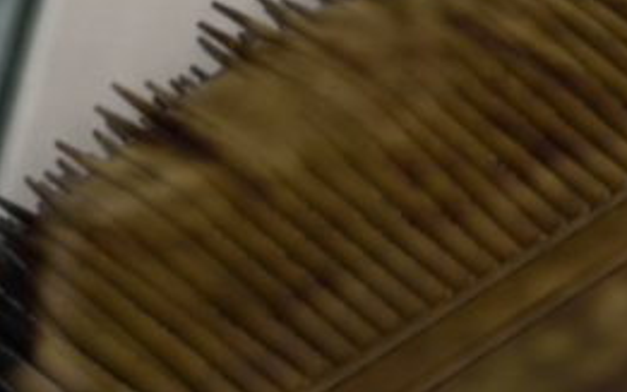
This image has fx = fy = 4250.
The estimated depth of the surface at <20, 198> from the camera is 17.1in.
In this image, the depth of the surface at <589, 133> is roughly 16.3in.
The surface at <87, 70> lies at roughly 17.7in from the camera.
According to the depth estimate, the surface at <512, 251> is 15.9in from the camera.
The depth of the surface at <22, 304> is 15.7in.
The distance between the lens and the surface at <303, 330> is 15.6in.
